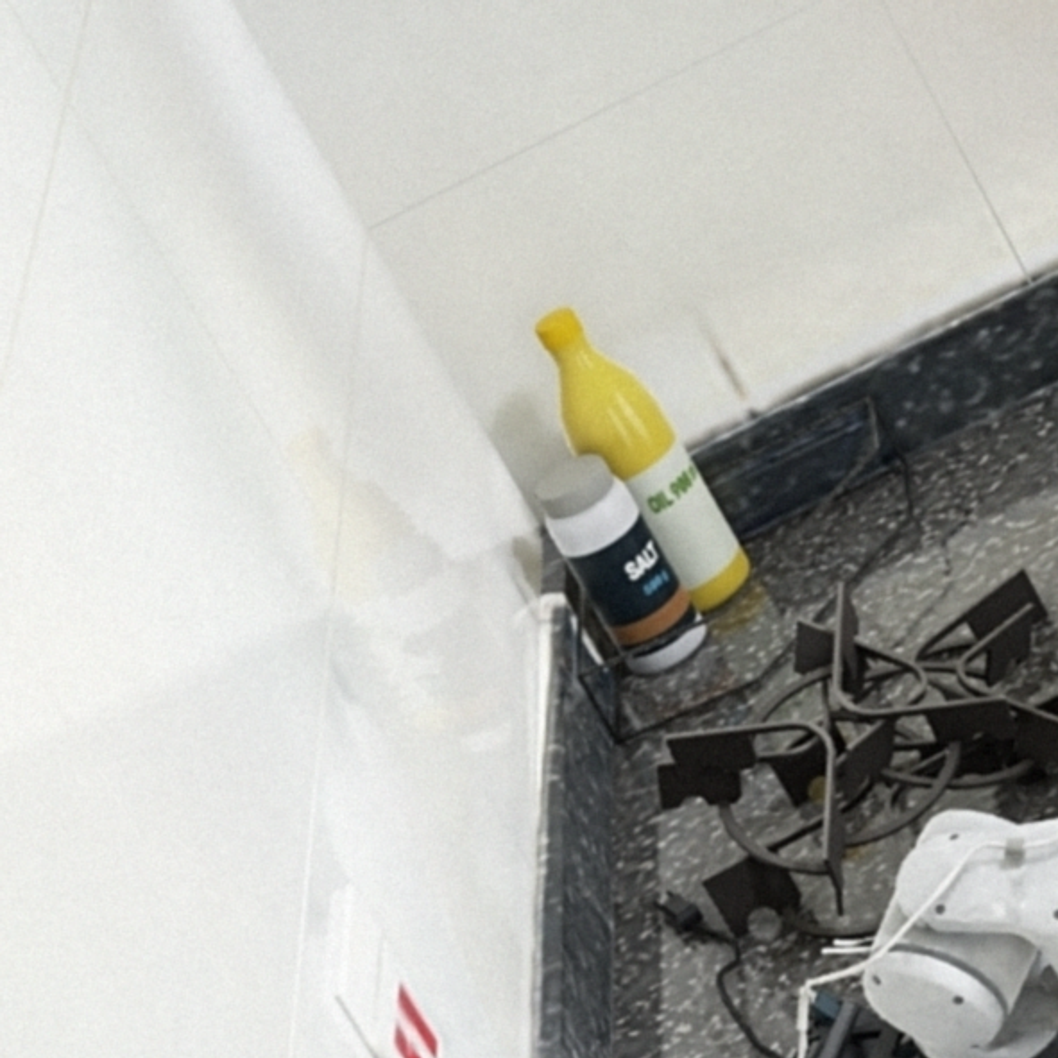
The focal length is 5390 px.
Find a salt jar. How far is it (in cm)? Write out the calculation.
Pixel: (647, 584)
Edges: (574, 574), (650, 530)
Size in pixels = √((650 − 574)² + (574 − 530)²) = 88 px
Physical size ≈ 6.1 cm
Distance from the camera = focal length × physical size / size in pixels = 5390 × 6.1 / 88 = 373.6 cm
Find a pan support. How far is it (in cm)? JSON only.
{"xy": [951, 733], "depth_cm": 333.7}
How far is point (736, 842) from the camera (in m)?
3.386
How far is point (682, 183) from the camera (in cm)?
378.6
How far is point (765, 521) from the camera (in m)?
3.887
